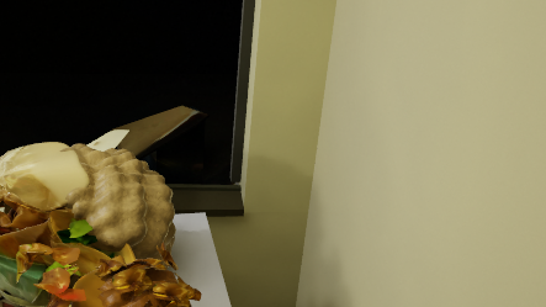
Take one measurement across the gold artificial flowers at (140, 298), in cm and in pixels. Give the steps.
Physical span ≈ 33.5 cm
Edges: (49, 300), (200, 298)
Span in the image = √((200 - 49)² + (300 - 298)²) = 151 px
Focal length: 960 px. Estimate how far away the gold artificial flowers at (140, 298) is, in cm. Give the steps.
Distance from the camera = focal length × physical span / span in the image = 960 × 33.5 / 151 = 213.0 cm
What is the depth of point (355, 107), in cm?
232.2
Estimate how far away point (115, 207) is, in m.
2.25
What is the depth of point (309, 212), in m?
2.89
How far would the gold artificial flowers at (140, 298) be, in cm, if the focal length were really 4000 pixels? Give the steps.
Distance from the camera = focal length × physical span / span in the image = 4000 × 33.5 / 151 = 887.4 cm
